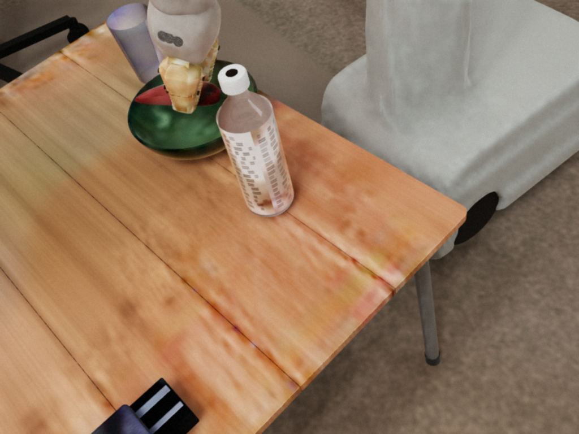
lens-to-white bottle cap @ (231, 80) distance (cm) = 62.1
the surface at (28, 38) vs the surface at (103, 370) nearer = surface at (103, 370)
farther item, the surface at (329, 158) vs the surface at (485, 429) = surface at (485, 429)
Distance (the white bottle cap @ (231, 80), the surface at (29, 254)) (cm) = 40.0
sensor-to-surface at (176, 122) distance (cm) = 91.0
